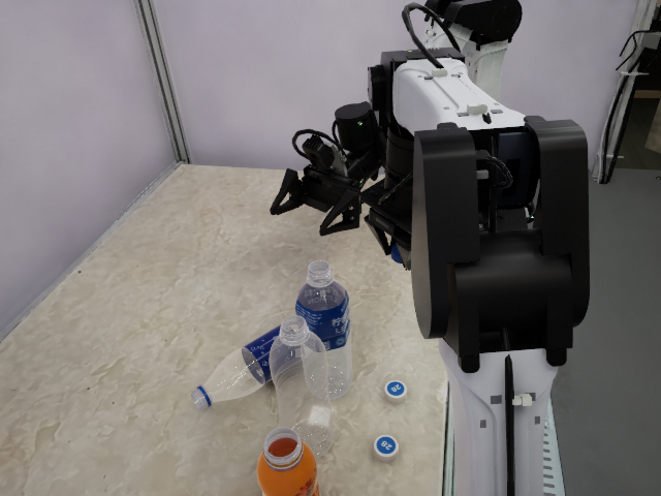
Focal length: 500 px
[INFO] further back: the point at 511,305 or the orange bottle near 293,467: the orange bottle near 293,467
[INFO] Euclidean distance the clear bottle near 296,348 to the orange bottle near 293,467: 11 centimeters
[INFO] greater camera distance (the point at 281,145, the clear bottle near 296,348): the point at 281,145
[INFO] farther object (the point at 179,238 | the point at 502,110): the point at 179,238
